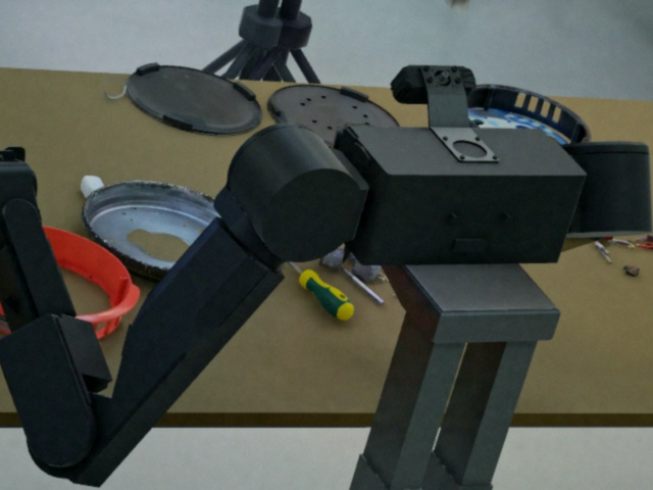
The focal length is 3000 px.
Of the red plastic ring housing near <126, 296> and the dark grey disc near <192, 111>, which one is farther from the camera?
The dark grey disc.
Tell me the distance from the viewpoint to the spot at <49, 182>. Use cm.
About 406 cm.
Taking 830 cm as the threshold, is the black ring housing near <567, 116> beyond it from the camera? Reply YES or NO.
NO.
